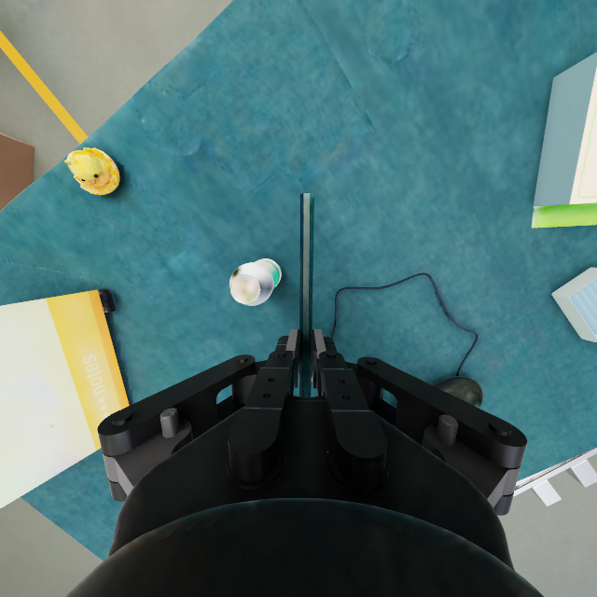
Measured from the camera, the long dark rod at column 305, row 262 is 141mm away.
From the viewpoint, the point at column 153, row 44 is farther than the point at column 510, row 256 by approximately 584mm.
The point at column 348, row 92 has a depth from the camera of 248mm.
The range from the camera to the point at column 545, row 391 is 317mm.
